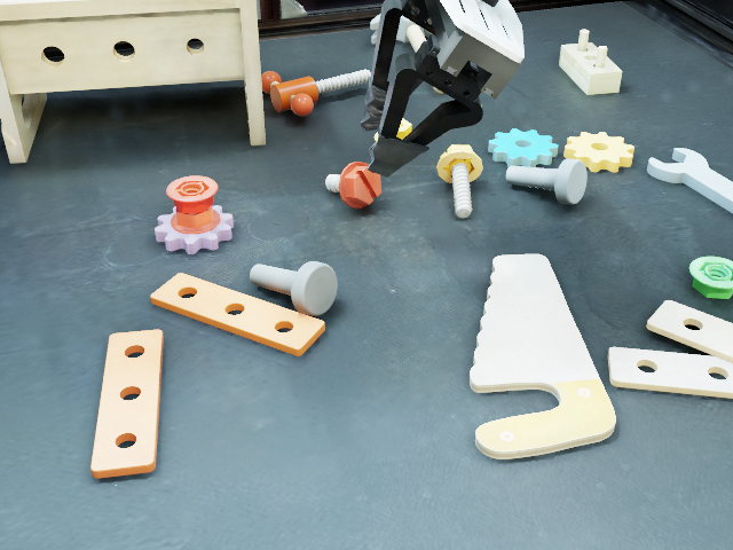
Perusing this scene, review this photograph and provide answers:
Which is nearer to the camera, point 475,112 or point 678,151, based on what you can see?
point 475,112

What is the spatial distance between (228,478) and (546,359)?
19.1 cm

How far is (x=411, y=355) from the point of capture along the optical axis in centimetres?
53.0

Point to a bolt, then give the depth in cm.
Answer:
(352, 188), 64.6 cm

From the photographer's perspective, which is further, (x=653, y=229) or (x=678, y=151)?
(x=678, y=151)

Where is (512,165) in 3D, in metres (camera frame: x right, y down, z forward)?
(0.114, -0.085, 0.713)

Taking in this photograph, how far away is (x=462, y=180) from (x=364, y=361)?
0.642 ft

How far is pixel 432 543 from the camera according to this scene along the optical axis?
421 mm

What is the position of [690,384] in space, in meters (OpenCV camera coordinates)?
(0.177, 0.060, 0.503)

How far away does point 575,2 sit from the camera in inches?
40.17

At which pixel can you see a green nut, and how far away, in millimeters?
[706,268], 580 millimeters

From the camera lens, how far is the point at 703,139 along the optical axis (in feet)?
2.480

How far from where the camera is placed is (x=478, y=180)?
69.9cm

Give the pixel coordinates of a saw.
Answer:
[538,352]

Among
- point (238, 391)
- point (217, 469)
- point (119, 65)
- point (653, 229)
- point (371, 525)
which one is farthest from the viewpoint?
point (119, 65)

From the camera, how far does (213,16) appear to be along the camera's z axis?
68.2 cm

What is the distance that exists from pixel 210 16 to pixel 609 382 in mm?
396

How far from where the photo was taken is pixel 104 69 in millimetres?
692

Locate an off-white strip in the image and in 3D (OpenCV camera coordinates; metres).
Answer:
(700, 383), at (0.183, 0.059, 0.504)

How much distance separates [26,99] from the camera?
0.786 meters

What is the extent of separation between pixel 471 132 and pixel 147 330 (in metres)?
0.350

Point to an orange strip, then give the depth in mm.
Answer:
(246, 324), 543 mm
